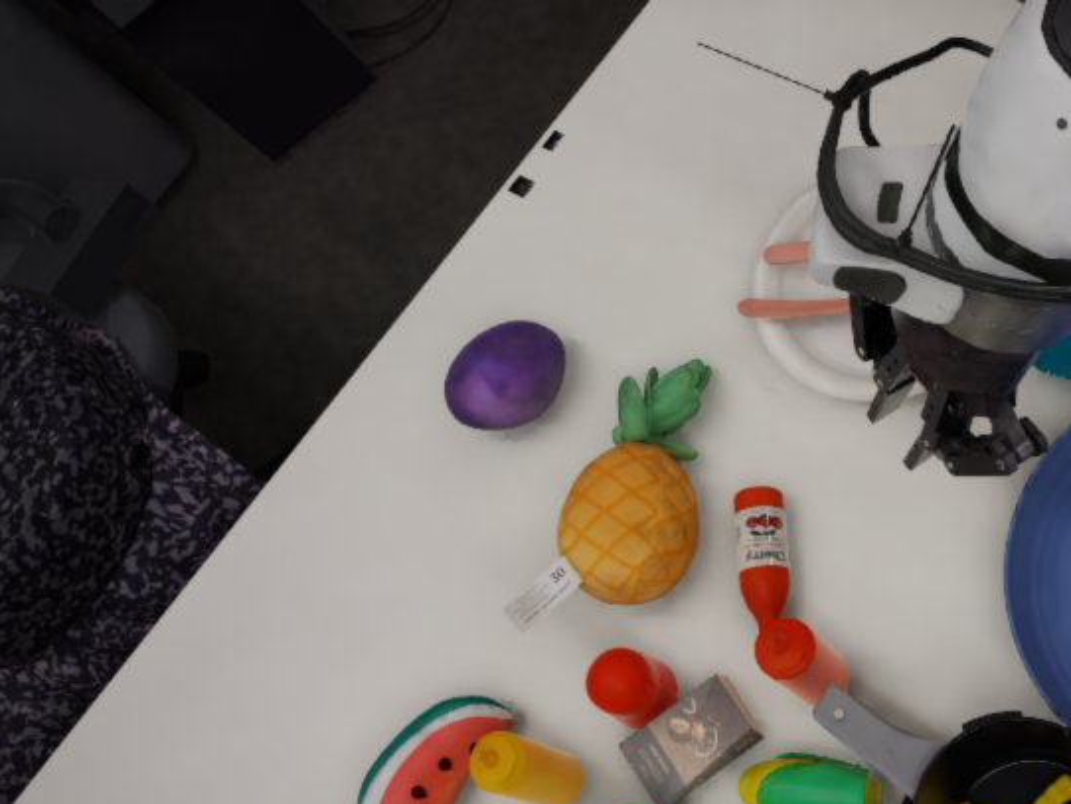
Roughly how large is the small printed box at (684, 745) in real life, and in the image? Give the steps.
Physical span ≈ 7.7 cm
Endpoints: (640, 778), (743, 703)
Span in pixels = √((743 - 640)² + (778 - 703)²) = 127 px
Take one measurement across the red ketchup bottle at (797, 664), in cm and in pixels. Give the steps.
Physical span ≈ 3.4 cm
Endpoints: (780, 684), (821, 639)
Span in pixels = √((821 - 780)² + (684 - 639)²) = 61 px
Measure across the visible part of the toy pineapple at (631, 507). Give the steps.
Physical span ≈ 8.6 cm
Endpoints: (575, 478), (697, 541)
Span in pixels = √((697 - 575)² + (541 - 478)²) = 137 px
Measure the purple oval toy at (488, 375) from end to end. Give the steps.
Physical span ≈ 7.8 cm
Endpoints: (446, 375), (563, 375)
Span in pixels = 563 - 446 = 117 px
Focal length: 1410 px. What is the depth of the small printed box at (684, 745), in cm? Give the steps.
Depth = focal length · physical span / span in pixels = 1410 · 7.7 / 127 = 85.5 cm
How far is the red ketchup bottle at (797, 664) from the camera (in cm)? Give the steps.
Depth = focal length · physical span / span in pixels = 1410 · 3.4 / 61 = 78.6 cm
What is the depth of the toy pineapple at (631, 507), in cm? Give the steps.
Depth = focal length · physical span / span in pixels = 1410 · 8.6 / 137 = 88.5 cm
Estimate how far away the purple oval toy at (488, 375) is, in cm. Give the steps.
Depth = focal length · physical span / span in pixels = 1410 · 7.8 / 117 = 94.0 cm
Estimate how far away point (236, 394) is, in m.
2.056
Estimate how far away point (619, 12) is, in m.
2.099
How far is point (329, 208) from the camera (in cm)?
213.0
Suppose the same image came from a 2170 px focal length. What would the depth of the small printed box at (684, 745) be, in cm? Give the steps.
Depth = focal length · physical span / span in pixels = 2170 · 7.7 / 127 = 131.6 cm
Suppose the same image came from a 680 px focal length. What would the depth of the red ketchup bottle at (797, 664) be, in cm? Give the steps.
Depth = focal length · physical span / span in pixels = 680 · 3.4 / 61 = 37.9 cm
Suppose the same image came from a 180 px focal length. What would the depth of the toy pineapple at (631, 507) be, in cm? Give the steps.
Depth = focal length · physical span / span in pixels = 180 · 8.6 / 137 = 11.3 cm
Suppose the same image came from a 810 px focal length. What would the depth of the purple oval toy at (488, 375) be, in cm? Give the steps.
Depth = focal length · physical span / span in pixels = 810 · 7.8 / 117 = 54.0 cm
